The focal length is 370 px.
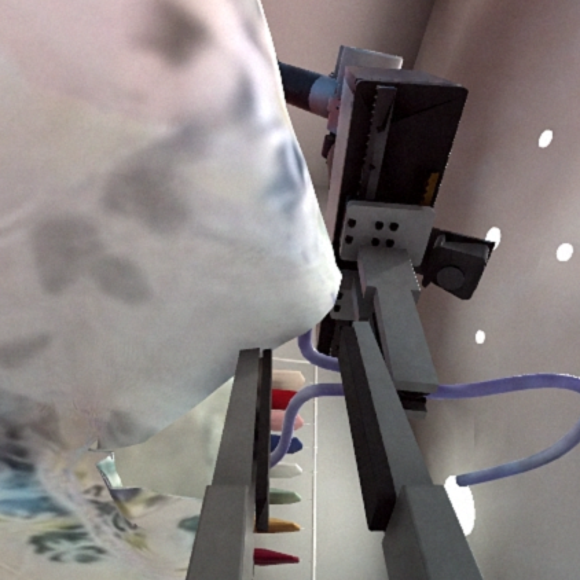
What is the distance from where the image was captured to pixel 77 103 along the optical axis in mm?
60

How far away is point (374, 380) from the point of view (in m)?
0.08

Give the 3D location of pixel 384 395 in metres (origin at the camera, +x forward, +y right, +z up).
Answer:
(0.078, 0.020, -0.022)

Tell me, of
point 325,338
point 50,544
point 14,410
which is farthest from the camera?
point 325,338

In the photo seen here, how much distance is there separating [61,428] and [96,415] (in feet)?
0.05

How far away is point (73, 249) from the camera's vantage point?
0.249 ft

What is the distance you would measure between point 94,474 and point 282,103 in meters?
0.12

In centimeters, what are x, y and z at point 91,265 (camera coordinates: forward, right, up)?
(7.8, -4.2, 0.5)

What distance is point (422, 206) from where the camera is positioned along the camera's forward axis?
166mm

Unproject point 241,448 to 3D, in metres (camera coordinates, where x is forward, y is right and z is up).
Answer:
(0.067, -0.009, -0.029)

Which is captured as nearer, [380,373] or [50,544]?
[380,373]

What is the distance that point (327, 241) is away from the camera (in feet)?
0.30

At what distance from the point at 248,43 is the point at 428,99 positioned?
0.373 feet

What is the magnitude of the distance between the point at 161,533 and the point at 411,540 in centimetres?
12.4

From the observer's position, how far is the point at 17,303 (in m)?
0.08

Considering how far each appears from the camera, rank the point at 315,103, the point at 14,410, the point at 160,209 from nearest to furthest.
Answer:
the point at 160,209
the point at 14,410
the point at 315,103

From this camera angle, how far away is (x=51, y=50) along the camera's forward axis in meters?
0.06

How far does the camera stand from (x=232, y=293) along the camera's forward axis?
0.08m

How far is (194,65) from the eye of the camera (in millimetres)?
59

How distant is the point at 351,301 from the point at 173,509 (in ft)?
0.39

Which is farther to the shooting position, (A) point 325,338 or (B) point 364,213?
(A) point 325,338

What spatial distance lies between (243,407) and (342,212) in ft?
0.41

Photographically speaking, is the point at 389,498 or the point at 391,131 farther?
the point at 391,131
